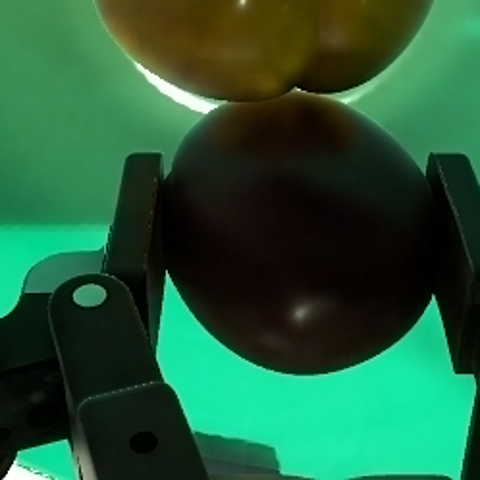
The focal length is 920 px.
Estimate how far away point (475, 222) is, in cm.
14.9
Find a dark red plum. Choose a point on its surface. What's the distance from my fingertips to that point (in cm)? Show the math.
Where the fingertips would meet: at (294, 178), depth ≈ 17.6 cm
Dark red plum: at (259, 261), depth ≈ 14.7 cm
Forward = object depth − fingertip depth = 14.7 − 17.6 = -2.9 cm
Right of the fingertips ≈ -0.7 cm
Down from the fingertips ≈ 1.2 cm
Distance = √(forward² + right² + down²) = √((-2.9)² + (-0.7)² + 1.2²) = 3.2 cm
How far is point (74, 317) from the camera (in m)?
0.127
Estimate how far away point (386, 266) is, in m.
0.148
